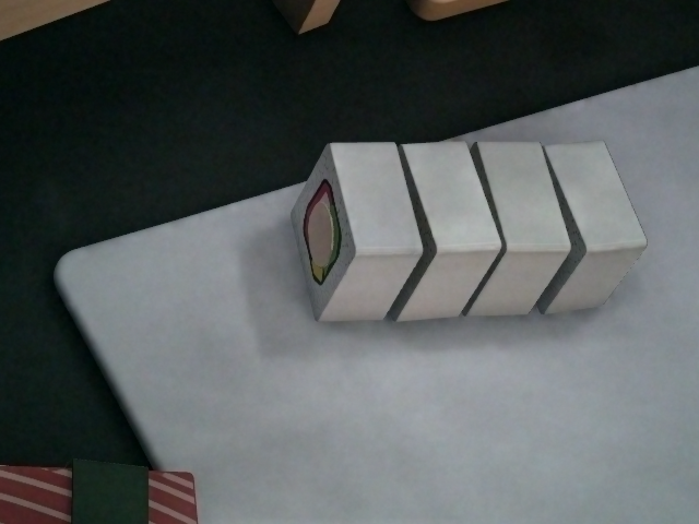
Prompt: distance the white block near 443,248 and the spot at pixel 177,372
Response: roughly 8.2 centimeters

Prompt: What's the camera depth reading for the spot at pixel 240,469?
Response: roughly 80.8 centimeters

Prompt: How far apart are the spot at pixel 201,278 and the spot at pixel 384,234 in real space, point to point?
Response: roughly 5.6 centimeters

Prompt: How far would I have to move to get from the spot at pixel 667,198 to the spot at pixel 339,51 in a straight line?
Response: roughly 11.1 centimeters

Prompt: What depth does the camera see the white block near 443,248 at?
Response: roughly 82.2 centimeters

